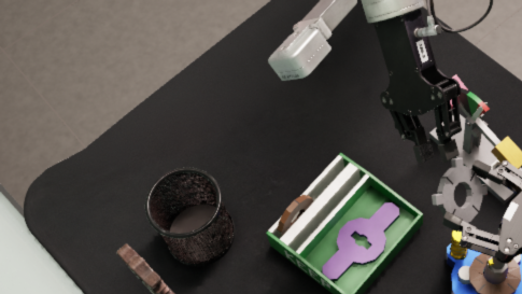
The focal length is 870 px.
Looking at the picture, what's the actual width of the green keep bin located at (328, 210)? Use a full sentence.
The width across the green keep bin located at (328, 210) works out to 5.3 inches.
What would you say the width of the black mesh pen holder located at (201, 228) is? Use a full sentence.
A gripper closing on the black mesh pen holder located at (201, 228) needs an opening of about 3.1 inches.
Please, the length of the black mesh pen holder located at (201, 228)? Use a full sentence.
The longest side of the black mesh pen holder located at (201, 228) is approximately 5.0 inches.
